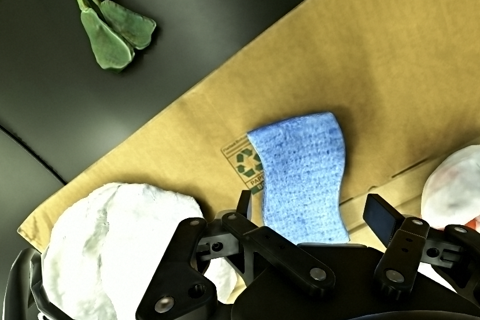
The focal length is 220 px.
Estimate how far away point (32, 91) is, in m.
0.410
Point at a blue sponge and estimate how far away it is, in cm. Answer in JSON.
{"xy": [305, 150], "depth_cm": 16.3}
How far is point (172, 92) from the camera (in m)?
0.408
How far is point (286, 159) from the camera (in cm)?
16.6
